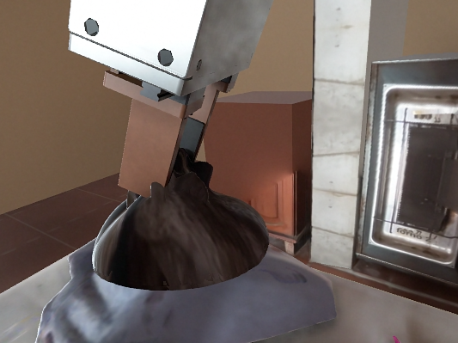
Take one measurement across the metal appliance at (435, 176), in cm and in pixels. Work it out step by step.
Actual size ≈ 83.9 cm
Endpoints: (428, 275), (446, 52)
Size in pixels = √((446 - 428)² + (275 - 52)²) = 224 px
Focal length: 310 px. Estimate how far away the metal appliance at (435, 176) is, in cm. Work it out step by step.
Depth = focal length · actual size / size in pixels = 310 · 83.9 / 224 = 116.1 cm
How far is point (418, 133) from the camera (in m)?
1.079
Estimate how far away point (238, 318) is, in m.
0.185
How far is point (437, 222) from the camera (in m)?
1.135
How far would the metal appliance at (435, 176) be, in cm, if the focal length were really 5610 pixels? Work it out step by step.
Depth = focal length · actual size / size in pixels = 5610 · 83.9 / 224 = 2101.2 cm
